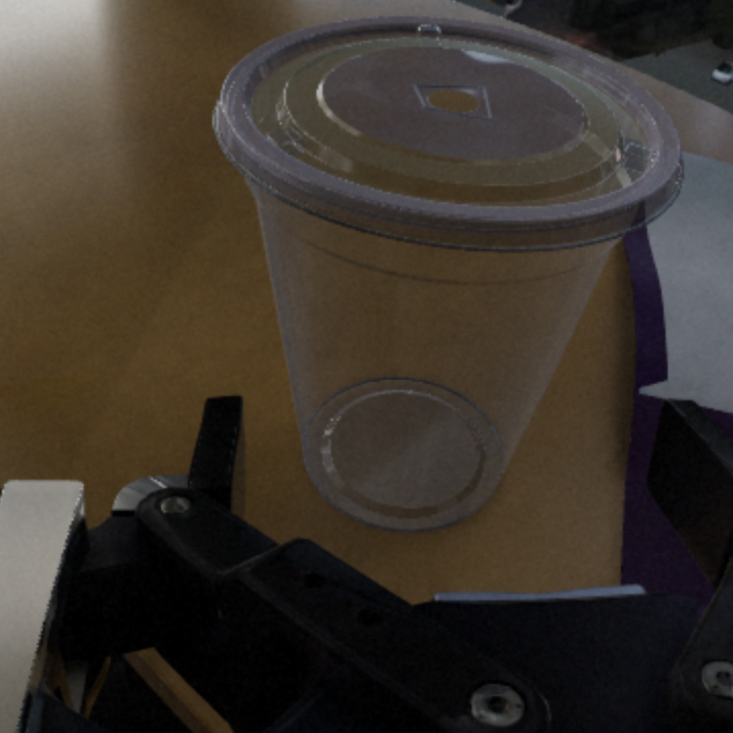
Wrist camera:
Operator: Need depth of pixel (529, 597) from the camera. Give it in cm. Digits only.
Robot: 10.1
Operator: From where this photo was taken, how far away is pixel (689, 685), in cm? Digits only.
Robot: 7.5
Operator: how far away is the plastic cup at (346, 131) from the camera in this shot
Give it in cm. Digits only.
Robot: 15.1
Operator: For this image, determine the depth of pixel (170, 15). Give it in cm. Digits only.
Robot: 51.7
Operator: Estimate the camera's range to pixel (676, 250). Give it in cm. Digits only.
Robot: 33.1
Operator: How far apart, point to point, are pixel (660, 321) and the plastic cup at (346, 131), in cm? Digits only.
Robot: 17.3
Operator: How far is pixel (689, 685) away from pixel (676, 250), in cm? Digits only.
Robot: 28.8
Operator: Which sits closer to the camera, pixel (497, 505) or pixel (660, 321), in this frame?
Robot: pixel (497, 505)
